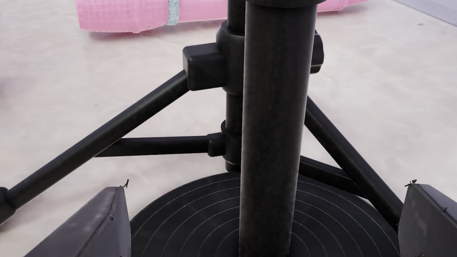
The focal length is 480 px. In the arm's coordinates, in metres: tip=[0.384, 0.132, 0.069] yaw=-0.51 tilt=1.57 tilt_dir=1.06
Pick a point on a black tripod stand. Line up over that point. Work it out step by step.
Black tripod stand: at (219, 58)
Where the gripper would land: below the image
Gap right in the image ≈ -0.011 m
Gap up in the image ≈ 0.081 m
Image right, in the arm's axes = (cos(yaw), sin(yaw)) = (cos(-0.51), sin(-0.51)) = (0.873, -0.488)
Image up, in the arm's axes = (-sin(yaw), cos(yaw)) = (0.488, 0.873)
Move = gap right × image right + gap up × image up = -0.011 × (0.873, -0.488) + 0.081 × (0.488, 0.873) = (0.030, 0.076) m
New position = tip + move = (0.384, 0.132) + (0.030, 0.076) = (0.414, 0.208) m
Length of the move = √(0.030² + 0.076²) = 0.082 m
Lined up already (within 0.02 m)? 0.082 ≥ 0.02, so no
